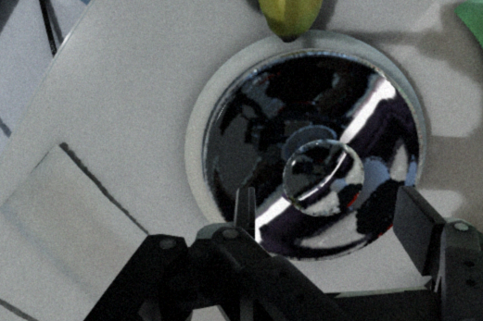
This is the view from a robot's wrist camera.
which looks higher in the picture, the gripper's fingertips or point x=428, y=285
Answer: The gripper's fingertips are higher in the picture.
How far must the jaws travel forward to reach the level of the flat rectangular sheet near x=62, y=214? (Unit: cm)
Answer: Roughly 9.0 cm.
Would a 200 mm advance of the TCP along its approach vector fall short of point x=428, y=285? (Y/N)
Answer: N
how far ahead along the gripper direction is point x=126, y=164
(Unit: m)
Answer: Approx. 0.092 m.
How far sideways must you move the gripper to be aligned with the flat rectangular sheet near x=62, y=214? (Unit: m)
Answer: 0.169 m left, more or less.
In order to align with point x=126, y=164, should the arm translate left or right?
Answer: left
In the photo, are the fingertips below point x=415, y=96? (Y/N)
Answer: Y.
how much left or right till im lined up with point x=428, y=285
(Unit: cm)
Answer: 10.2 cm right or so.
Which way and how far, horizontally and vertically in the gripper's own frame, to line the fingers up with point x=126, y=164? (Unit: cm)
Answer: Shift 11.5 cm left and 1.2 cm down.
